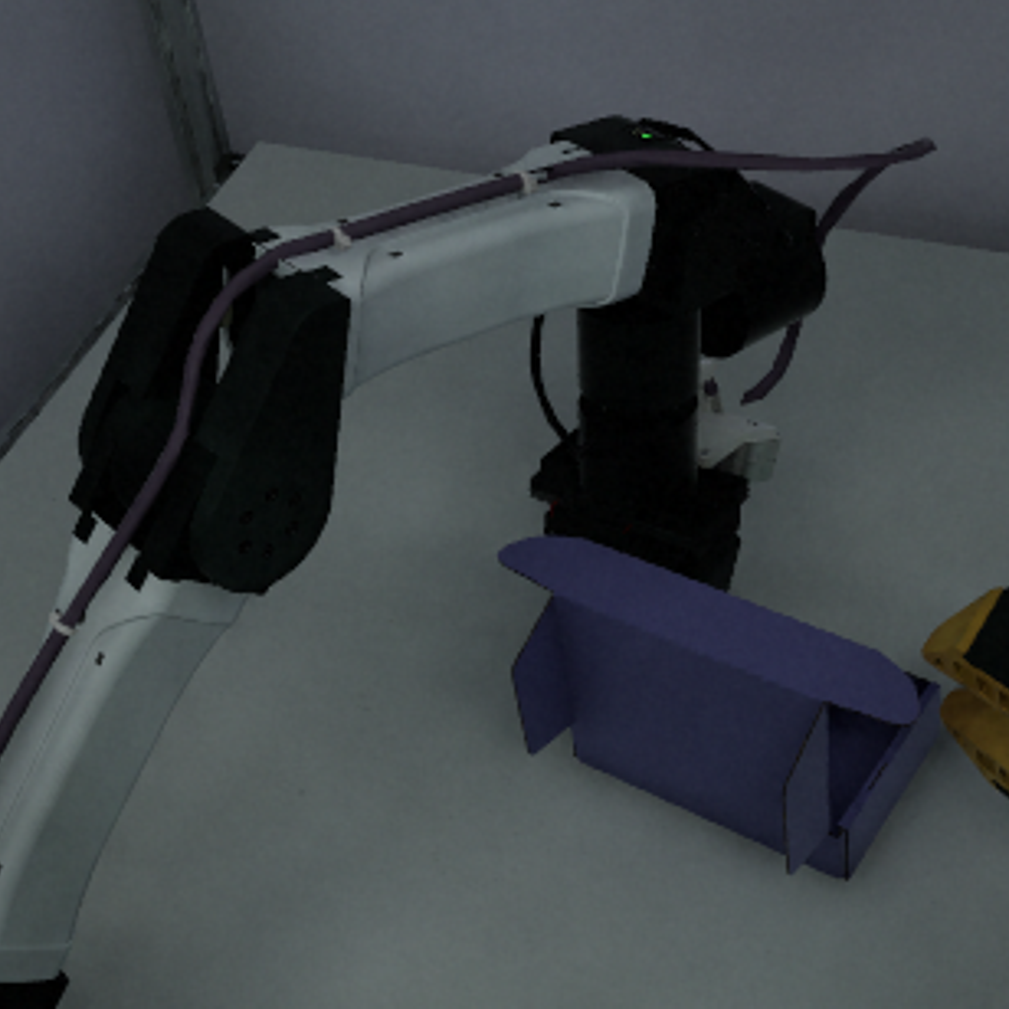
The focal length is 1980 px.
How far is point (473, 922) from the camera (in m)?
0.979
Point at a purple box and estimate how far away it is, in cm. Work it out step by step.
Pixel: (647, 663)
Endpoints: (534, 624), (900, 793)
Apparent size = √((900 - 534)² + (793 - 624)²) = 403 px
Real size ≈ 19.9 cm
Depth = focal length × real size / apparent size = 1980 × 19.9 / 403 = 97.8 cm
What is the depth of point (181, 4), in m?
1.440
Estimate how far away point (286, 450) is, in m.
0.756
